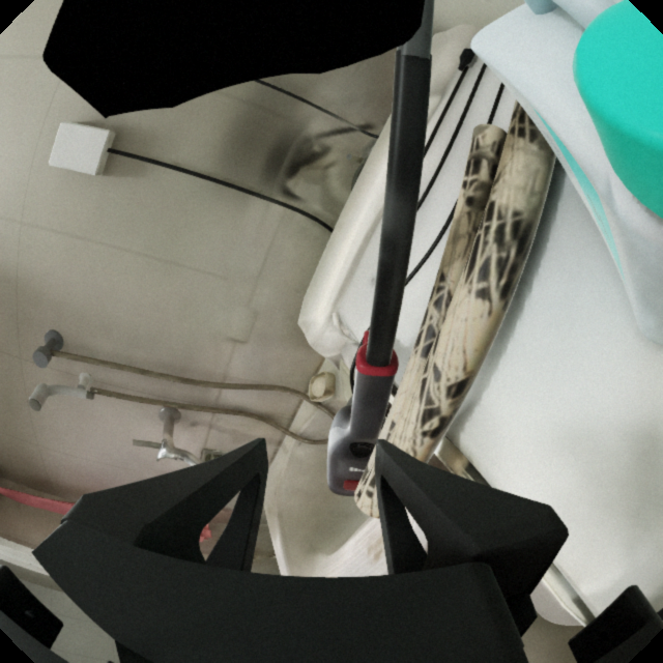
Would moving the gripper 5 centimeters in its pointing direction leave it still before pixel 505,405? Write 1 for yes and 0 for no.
1
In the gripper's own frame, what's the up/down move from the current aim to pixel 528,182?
It's 13.8 centimeters up.
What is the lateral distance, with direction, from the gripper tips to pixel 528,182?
Close to 15.4 centimeters right.
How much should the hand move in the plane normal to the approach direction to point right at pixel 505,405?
Move the gripper 14.5 centimeters right and 3.9 centimeters down.
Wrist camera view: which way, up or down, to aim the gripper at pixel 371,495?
Move down in the image.
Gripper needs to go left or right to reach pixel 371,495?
right
